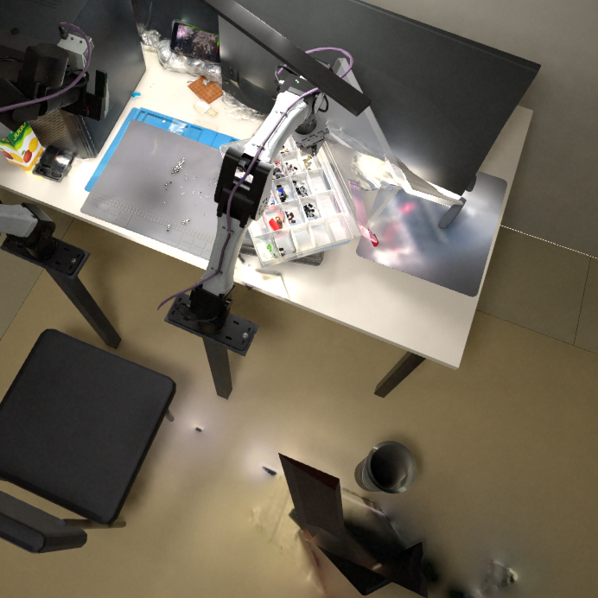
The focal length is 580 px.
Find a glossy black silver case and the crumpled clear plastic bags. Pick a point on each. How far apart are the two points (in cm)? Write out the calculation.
Glossy black silver case: at (50, 167), depth ≈ 153.2 cm
Crumpled clear plastic bags: at (185, 63), depth ≈ 165.1 cm
Difference in the image plane ≈ 46.4 cm
Depth difference = 165.1 − 153.2 = 11.9 cm
Straight-line distance = √(difference in the image plane² + depth difference²) = √(46.4² + 11.9²) = 47.9 cm
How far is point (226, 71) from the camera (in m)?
1.520
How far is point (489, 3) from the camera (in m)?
1.567
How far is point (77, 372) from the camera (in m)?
1.656
